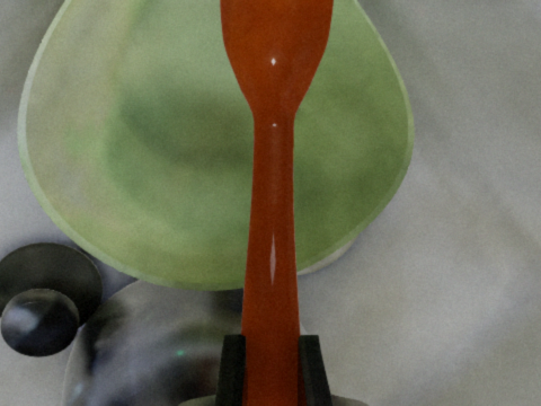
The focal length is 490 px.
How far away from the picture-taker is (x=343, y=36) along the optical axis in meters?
0.270

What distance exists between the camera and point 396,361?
430 mm

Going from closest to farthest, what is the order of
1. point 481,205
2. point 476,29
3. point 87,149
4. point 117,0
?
point 476,29 → point 117,0 → point 87,149 → point 481,205

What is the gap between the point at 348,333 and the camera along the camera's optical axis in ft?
1.341

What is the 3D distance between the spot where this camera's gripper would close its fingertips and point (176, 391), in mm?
124

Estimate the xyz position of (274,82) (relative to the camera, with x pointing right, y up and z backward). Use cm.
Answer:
(0.1, 3.5, -14.2)

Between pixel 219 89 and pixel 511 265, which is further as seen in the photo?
pixel 511 265

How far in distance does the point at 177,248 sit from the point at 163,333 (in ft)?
0.161

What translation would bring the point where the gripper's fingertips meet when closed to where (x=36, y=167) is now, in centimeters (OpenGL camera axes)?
(-11.4, 6.9, -7.6)

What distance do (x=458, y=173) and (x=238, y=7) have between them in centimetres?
26.9

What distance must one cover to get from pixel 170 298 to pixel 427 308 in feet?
0.741

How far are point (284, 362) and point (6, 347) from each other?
280mm

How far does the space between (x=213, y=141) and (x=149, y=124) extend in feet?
0.140

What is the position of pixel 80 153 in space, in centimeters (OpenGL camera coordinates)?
(-10.7, 2.7, -27.0)

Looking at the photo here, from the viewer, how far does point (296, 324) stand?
152mm

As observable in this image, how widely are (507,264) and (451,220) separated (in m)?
0.071

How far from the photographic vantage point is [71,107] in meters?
0.261

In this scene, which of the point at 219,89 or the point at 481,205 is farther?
the point at 481,205

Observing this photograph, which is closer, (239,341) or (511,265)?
(239,341)

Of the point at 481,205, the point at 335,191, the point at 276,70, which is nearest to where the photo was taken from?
the point at 276,70

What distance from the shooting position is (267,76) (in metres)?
0.141

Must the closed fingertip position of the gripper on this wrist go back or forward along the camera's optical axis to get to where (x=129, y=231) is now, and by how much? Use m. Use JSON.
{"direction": "forward", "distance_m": 0.119}

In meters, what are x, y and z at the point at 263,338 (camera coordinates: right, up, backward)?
(-0.002, -0.042, -0.151)

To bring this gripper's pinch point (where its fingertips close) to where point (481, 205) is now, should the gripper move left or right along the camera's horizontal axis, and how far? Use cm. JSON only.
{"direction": "right", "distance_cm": 16.3}

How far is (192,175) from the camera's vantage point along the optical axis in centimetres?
31.9

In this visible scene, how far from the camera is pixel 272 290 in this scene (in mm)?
150

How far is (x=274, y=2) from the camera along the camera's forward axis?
138 mm
